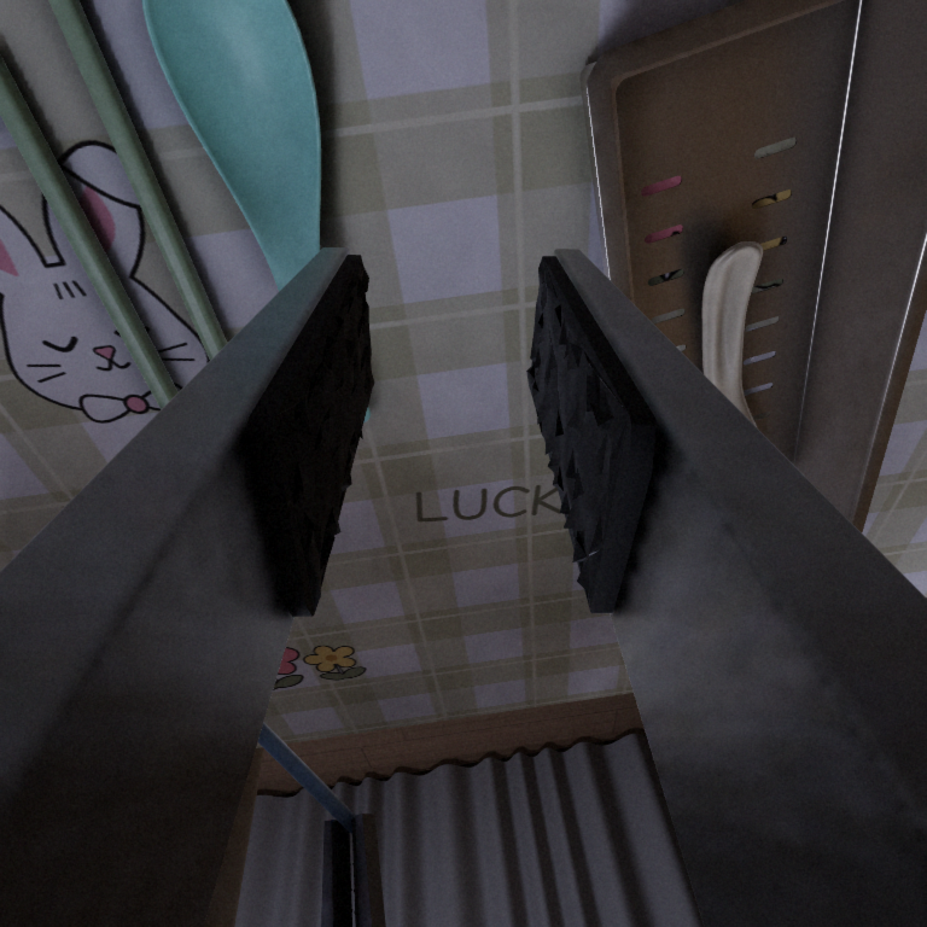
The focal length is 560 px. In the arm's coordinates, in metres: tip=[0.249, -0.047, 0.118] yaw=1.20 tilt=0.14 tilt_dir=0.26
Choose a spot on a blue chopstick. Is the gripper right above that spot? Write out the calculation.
Blue chopstick: pixel (312, 786)
Spot straight below the gripper: (422, 166)
Offset right in the image ≈ -0.065 m
Offset up in the image ≈ -0.246 m
Image right, in the arm's axes = (cos(yaw), sin(yaw)) = (cos(1.20), sin(1.20)) = (0.362, 0.932)
Image up, in the arm's axes = (-sin(yaw), cos(yaw)) = (-0.932, 0.362)
Move = offset right * image right + offset up * image up = -0.065 * (0.362, 0.932) + (-0.246) * (-0.932, 0.362) = (0.206, -0.150) m
Goal = tip + move = (0.249, -0.047) + (0.206, -0.150) = (0.455, -0.197) m
Distance to move = sqrt(0.206^2 + (-0.150)^2) = 0.255 m
Lined up (within 0.02 m)? 0.255 >= 0.02, so no
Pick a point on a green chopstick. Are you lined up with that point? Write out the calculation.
Green chopstick: pixel (209, 328)
Spot straight below the gripper: (422, 166)
Offset right in the image ≈ -0.074 m
Offset up in the image ≈ -0.047 m
Image right, in the arm's axes = (cos(yaw), sin(yaw)) = (cos(1.20), sin(1.20)) = (0.362, 0.932)
Image up, in the arm's axes = (-sin(yaw), cos(yaw)) = (-0.932, 0.362)
Move = offset right * image right + offset up * image up = -0.074 * (0.362, 0.932) + (-0.047) * (-0.932, 0.362) = (0.017, -0.086) m
Goal = tip + move = (0.249, -0.047) + (0.017, -0.086) = (0.266, -0.133) m
Distance to move = sqrt(0.017^2 + (-0.086)^2) = 0.088 m
Lined up (within 0.02 m)? 0.088 >= 0.02, so no
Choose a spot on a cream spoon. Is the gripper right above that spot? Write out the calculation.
Cream spoon: pixel (727, 355)
Spot straight below the gripper: (422, 166)
Offset right in the image ≈ 0.116 m
Offset up in the image ≈ -0.066 m
Image right, in the arm's axes = (cos(yaw), sin(yaw)) = (cos(1.20), sin(1.20)) = (0.362, 0.932)
Image up, in the arm's axes = (-sin(yaw), cos(yaw)) = (-0.932, 0.362)
Move = offset right * image right + offset up * image up = 0.116 * (0.362, 0.932) + (-0.066) * (-0.932, 0.362) = (0.104, 0.084) m
Goal = tip + move = (0.249, -0.047) + (0.104, 0.084) = (0.353, 0.037) m
Distance to move = sqrt(0.104^2 + 0.084^2) = 0.134 m
Lined up (within 0.02 m)? 0.134 >= 0.02, so no
